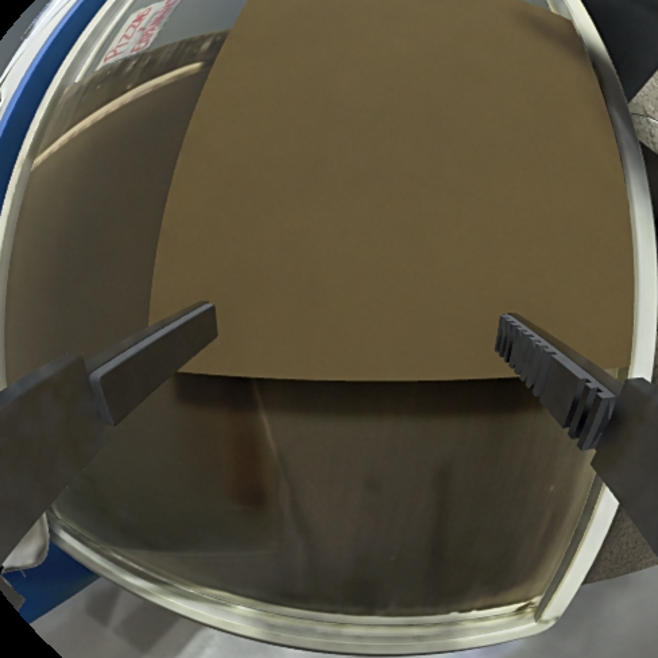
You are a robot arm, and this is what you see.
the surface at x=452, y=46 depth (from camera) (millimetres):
134
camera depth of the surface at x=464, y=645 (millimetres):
163
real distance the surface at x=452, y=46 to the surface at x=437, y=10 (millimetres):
46
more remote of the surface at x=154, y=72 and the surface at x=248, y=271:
surface at x=154, y=72
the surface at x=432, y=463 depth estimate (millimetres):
176
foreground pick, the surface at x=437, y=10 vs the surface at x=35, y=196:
surface at x=437, y=10
